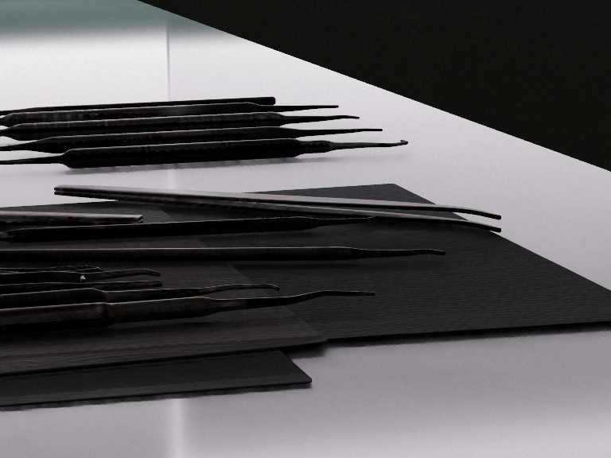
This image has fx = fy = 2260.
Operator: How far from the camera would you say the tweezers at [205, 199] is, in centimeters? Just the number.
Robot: 70.9
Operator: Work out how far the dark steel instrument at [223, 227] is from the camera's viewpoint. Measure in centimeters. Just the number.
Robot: 66.5
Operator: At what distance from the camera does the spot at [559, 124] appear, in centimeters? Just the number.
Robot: 192.4
